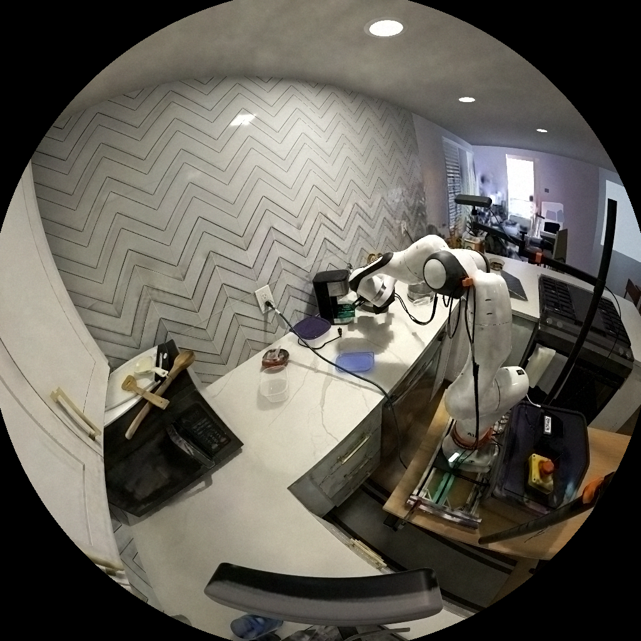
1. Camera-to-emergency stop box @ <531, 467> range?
33.1 centimeters
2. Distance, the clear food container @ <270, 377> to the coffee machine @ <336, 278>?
53.9 centimeters
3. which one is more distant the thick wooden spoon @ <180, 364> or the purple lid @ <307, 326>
the purple lid
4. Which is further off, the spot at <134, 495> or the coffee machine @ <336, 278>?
the coffee machine @ <336, 278>
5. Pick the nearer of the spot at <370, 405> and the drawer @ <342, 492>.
the spot at <370, 405>
